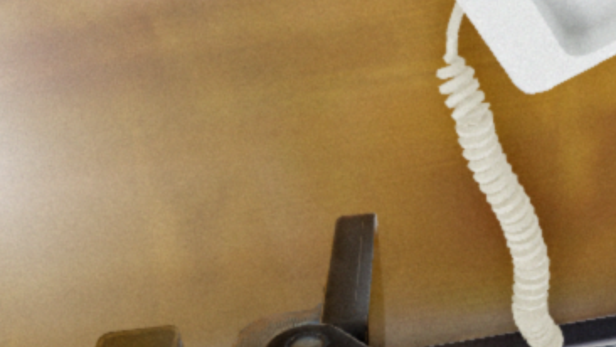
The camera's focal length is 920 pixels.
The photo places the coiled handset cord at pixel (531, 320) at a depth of 34.5 centimetres.
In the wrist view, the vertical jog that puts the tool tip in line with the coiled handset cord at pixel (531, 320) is 11.2 centimetres down.
